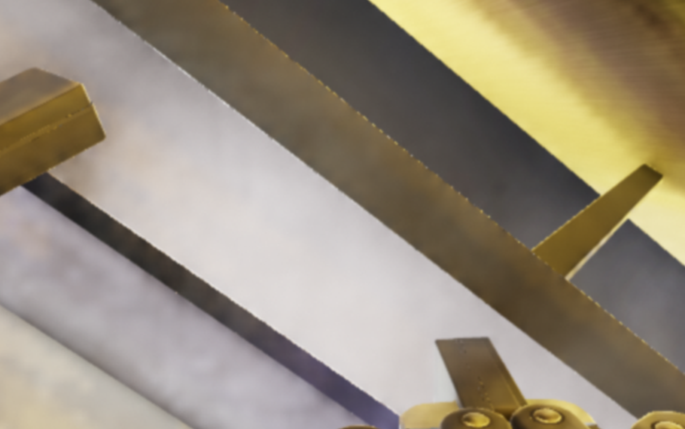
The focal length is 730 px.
Calculate the distance from the surface at x=647, y=186 to the surface at x=594, y=197. Use cm. Leave out the unit.

28.5

Can you tell how far the surface at x=669, y=419 is from the camera in cm? Leave out the unit.

12.3

Please tell me the depth of the surface at x=594, y=197 as seen from the camera. Use cm. Leave out the unit.

74.3

Tell me if the surface at x=42, y=389 is nearer to the camera than 20 cm. Answer yes or no.

No.

